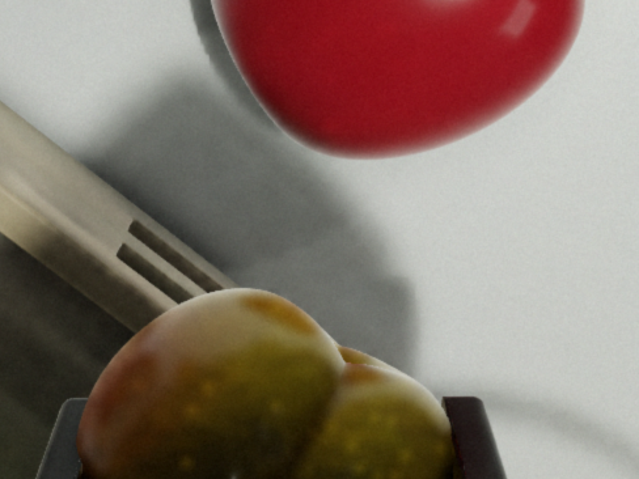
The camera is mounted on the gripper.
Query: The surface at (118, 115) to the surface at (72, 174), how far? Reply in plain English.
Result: 2.1 centimetres or so.
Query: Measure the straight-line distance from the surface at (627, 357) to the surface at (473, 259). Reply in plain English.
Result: Close to 5.0 centimetres.
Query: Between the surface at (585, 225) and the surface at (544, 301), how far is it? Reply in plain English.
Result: About 2.3 centimetres.
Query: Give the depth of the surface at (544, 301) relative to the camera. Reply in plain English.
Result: 33.7 centimetres or so.
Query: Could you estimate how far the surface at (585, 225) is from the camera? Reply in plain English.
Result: 33.1 centimetres or so.
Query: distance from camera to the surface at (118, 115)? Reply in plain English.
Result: It's 32.1 centimetres away.
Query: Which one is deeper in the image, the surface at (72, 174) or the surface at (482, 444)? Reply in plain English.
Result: The surface at (72, 174) lies farther out.
